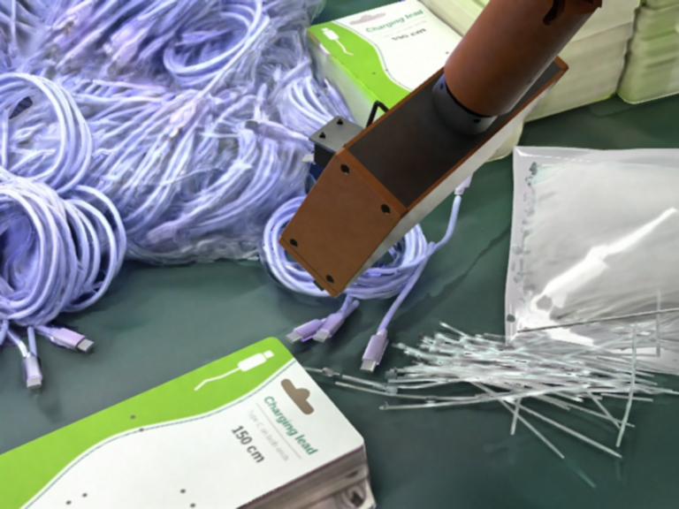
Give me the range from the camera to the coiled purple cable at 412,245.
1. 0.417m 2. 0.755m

2.

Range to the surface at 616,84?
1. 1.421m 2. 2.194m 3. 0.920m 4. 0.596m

3.

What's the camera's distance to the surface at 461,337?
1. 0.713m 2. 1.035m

1.

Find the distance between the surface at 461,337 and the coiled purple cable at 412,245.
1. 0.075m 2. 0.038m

1.

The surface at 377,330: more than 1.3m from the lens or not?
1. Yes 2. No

2.

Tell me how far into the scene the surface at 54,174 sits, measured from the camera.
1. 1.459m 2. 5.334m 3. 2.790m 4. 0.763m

4.

